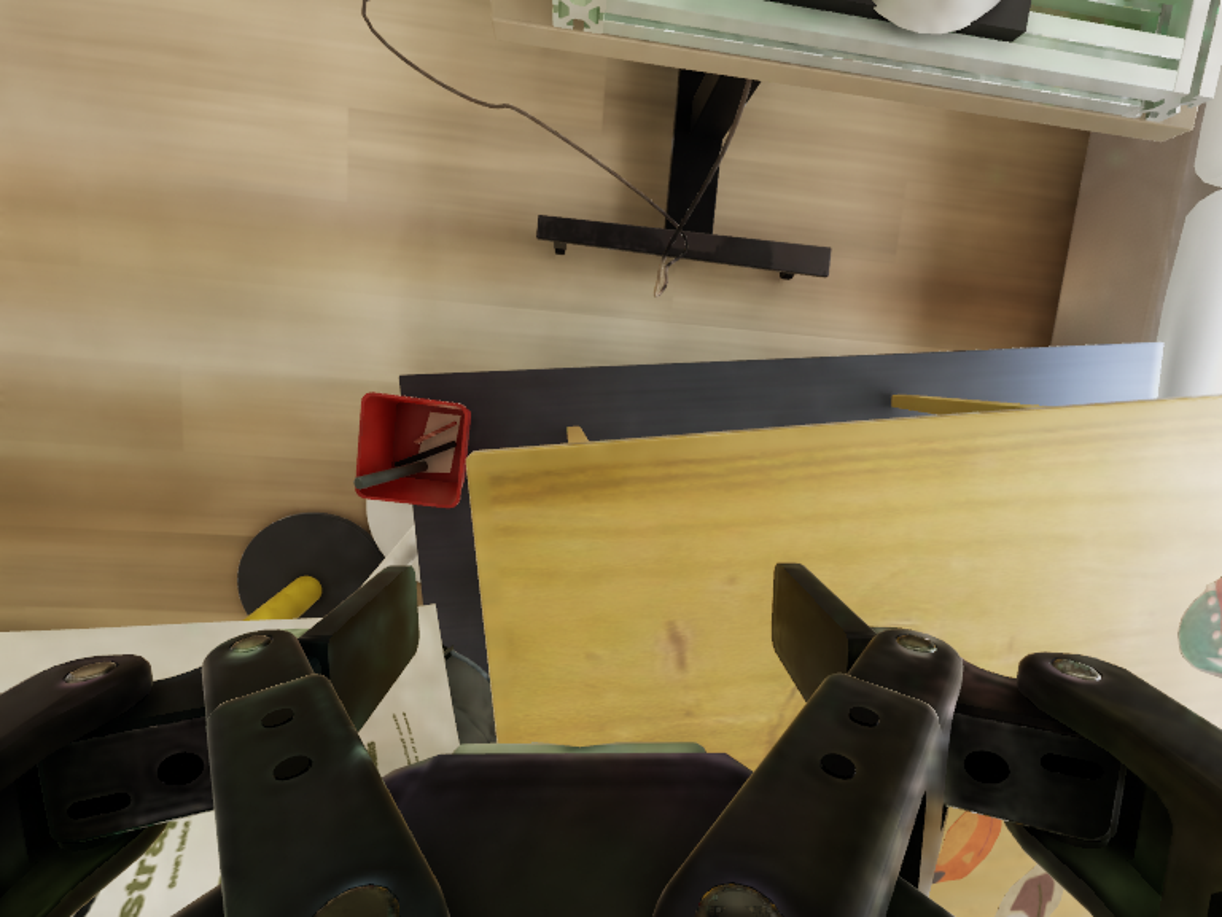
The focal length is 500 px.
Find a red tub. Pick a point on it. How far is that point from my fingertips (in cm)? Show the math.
Where the fingertips would meet: pixel (596, 582), depth ~ 13.4 cm
Red tub: pixel (377, 422), depth ~ 66.6 cm
Ahead = object depth - fingertip depth = 66.6 - 13.4 = 53.2 cm
Right of the fingertips ~ -30.4 cm
Down from the fingertips ~ -8.0 cm
Total distance = sqrt(ahead**2 + right**2 + down**2) = sqrt(53.2**2 + (-30.4)**2 + (-8.0)**2) = 61.8 cm
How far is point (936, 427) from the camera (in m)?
0.237
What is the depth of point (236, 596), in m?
1.138
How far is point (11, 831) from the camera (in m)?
0.063
